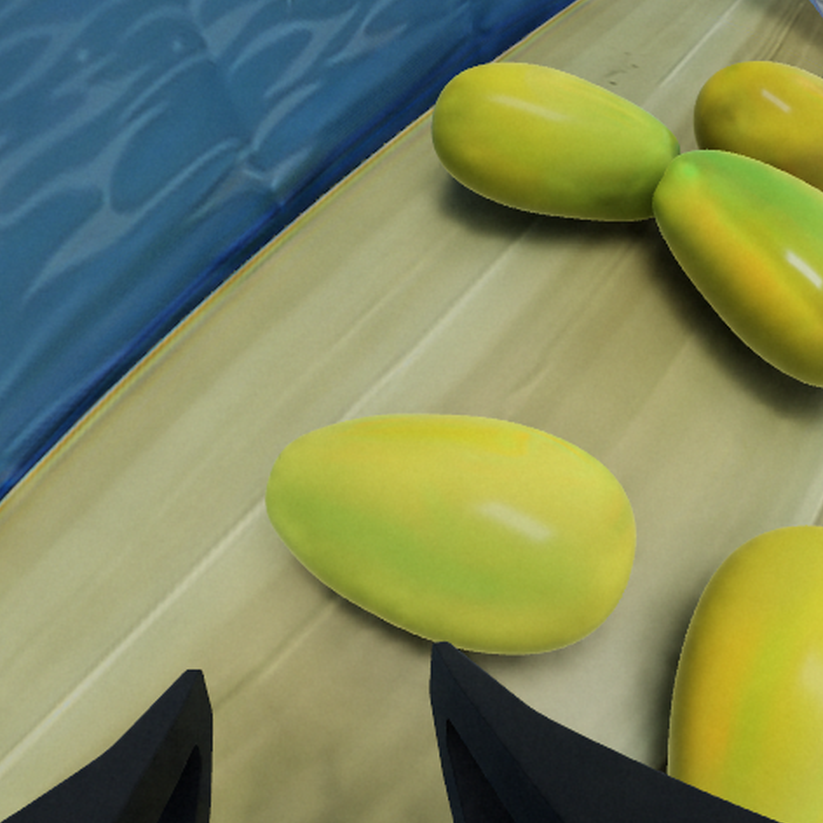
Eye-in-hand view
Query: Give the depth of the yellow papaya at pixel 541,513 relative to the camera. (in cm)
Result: 13.7 cm.
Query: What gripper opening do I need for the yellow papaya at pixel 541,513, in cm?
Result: 6.2 cm.
